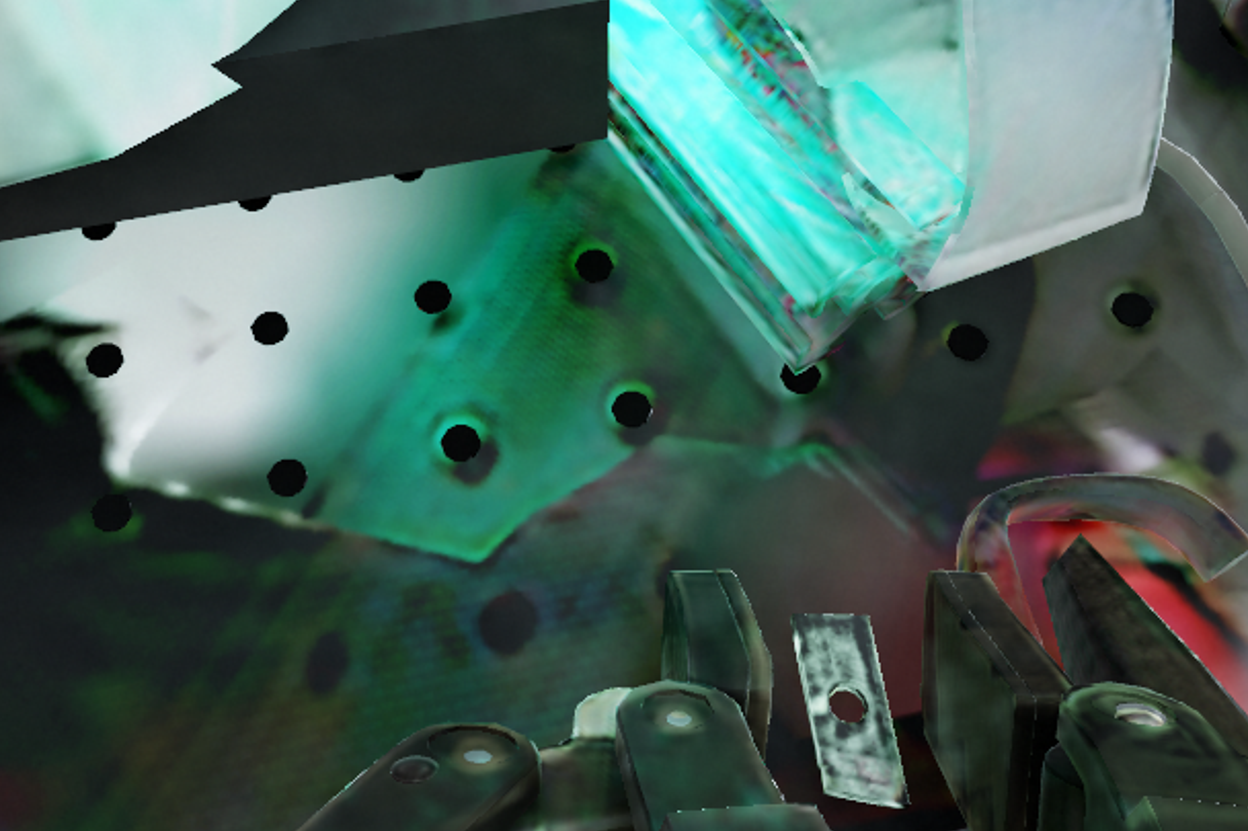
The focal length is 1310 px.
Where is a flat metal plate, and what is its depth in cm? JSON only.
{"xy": [850, 762], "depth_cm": 16.2}
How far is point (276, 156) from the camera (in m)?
0.177
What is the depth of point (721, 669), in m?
0.132
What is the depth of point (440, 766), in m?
0.115
